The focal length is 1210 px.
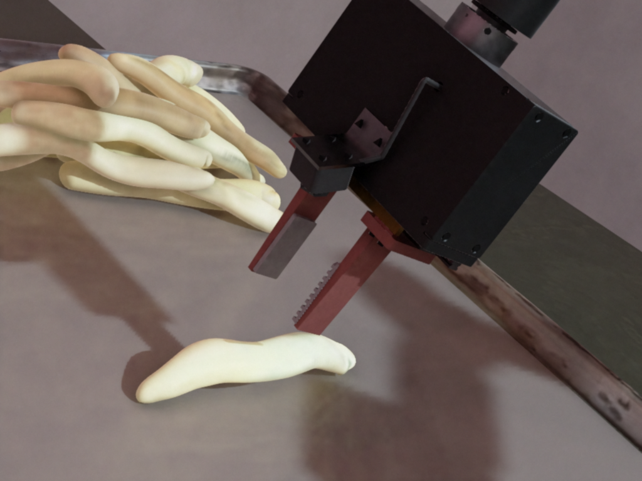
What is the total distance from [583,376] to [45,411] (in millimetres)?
373

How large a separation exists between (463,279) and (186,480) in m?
0.363

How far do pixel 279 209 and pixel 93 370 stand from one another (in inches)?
11.90

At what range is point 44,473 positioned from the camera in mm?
580

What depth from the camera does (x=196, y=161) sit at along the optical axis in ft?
2.884

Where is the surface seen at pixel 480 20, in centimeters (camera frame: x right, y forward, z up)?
(7.9, 60.3, 10.9)

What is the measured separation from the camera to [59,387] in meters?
0.645

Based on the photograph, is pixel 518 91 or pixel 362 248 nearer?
pixel 518 91

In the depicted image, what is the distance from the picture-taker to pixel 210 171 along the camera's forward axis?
966 mm

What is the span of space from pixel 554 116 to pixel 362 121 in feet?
0.334

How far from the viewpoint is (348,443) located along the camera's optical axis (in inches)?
26.79

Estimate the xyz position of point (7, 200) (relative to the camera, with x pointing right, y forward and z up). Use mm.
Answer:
(-211, 818, 27)

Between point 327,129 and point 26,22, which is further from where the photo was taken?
point 26,22

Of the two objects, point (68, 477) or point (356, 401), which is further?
point (356, 401)

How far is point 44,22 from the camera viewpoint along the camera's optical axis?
3.878 feet

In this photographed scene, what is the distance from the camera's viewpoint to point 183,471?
2.011 ft

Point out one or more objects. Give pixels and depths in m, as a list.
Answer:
- curved cream strip (234, 368): 0.664 m
- slender curved strip (232, 133): 0.928 m

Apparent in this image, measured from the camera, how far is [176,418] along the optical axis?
25.69 inches
